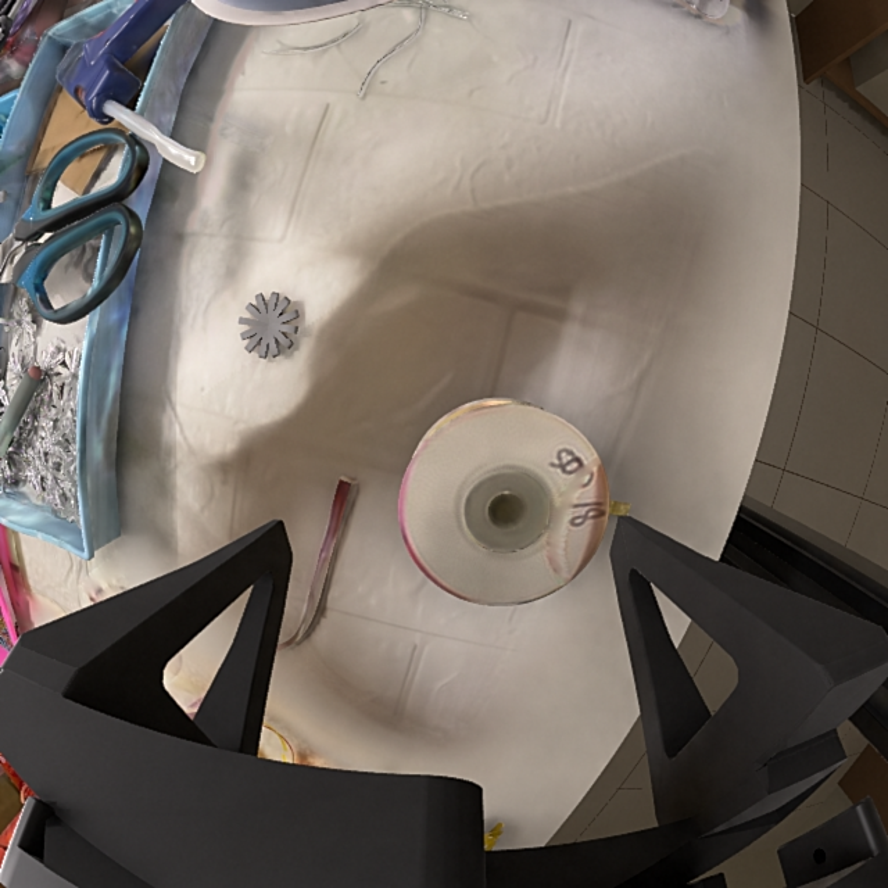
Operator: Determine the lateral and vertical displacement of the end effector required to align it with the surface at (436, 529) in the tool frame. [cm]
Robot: 0.4 left; 1.4 down
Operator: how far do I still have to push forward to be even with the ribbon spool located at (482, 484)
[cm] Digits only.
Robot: 2.7
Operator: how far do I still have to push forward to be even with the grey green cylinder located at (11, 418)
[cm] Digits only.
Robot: 6.2
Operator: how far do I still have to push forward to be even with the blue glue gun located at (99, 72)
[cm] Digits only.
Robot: 10.3
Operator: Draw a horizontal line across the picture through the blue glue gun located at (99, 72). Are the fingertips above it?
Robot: no
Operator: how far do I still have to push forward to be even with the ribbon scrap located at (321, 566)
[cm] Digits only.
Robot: 5.9
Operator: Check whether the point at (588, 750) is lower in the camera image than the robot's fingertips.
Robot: yes
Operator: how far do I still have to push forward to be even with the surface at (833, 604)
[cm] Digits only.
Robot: 7.5
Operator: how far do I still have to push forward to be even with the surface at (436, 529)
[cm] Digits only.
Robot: 2.2
